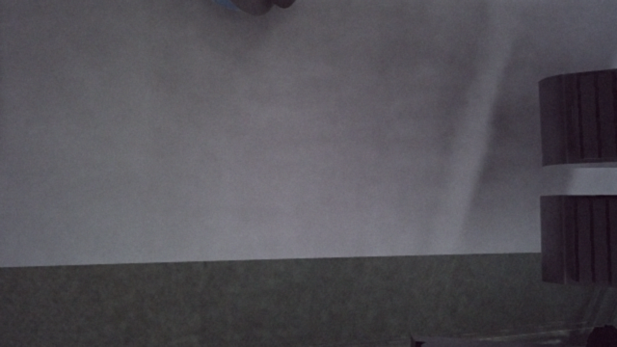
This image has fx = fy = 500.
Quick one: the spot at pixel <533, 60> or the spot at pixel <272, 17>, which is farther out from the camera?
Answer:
The spot at pixel <533, 60>.
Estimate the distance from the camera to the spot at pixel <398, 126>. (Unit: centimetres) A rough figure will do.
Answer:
Around 14 centimetres.
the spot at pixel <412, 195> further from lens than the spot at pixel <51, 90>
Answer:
Yes.
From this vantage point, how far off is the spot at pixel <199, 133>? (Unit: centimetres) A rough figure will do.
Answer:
Around 12 centimetres.
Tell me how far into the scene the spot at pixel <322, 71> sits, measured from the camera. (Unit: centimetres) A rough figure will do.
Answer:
Around 13 centimetres.
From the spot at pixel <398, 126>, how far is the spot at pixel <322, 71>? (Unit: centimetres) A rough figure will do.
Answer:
Around 3 centimetres.
